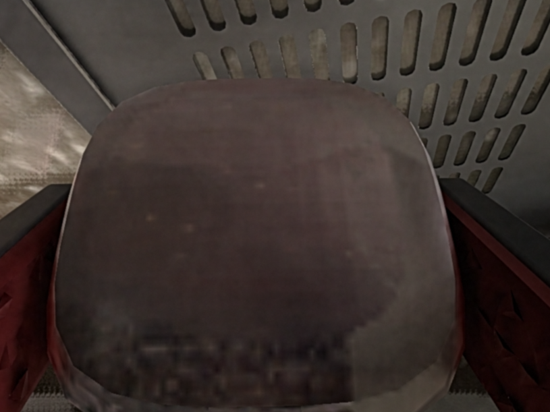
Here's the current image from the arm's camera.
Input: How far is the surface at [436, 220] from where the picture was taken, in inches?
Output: approx. 2.0 in
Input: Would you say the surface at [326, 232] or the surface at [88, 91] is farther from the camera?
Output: the surface at [88, 91]
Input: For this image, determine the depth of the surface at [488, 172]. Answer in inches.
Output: approx. 5.9 in
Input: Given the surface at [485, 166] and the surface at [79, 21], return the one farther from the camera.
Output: the surface at [485, 166]
